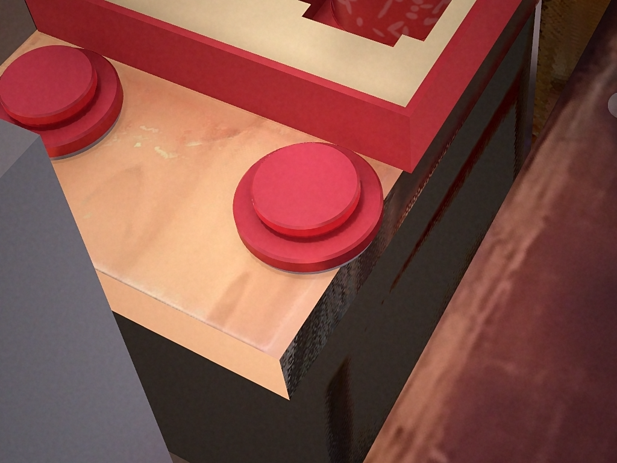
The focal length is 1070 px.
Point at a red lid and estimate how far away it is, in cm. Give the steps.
Position in the image: (313, 204)
Opposite edges: (232, 208), (383, 208)
Apparent span = 383 - 232 = 151 px
Actual span ≈ 9.5 cm
Depth = focal length × actual span / apparent span = 1070 × 9.5 / 151 = 67.3 cm
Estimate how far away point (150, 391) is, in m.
0.944
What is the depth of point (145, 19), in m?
0.725
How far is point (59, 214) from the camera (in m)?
0.259
